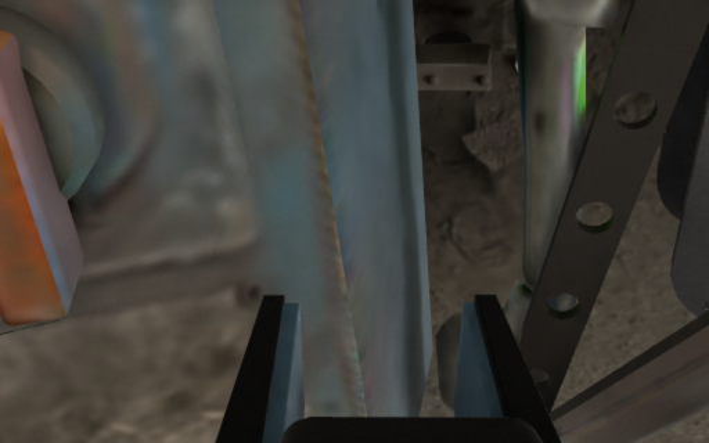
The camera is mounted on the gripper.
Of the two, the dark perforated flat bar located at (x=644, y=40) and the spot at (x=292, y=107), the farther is the dark perforated flat bar located at (x=644, y=40).
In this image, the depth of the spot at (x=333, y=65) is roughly 153 mm.
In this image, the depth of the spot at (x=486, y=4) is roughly 939 mm.
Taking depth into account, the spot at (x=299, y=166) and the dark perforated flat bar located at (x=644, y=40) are 98 mm apart.
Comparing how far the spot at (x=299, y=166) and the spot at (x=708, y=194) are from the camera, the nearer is the spot at (x=299, y=166).
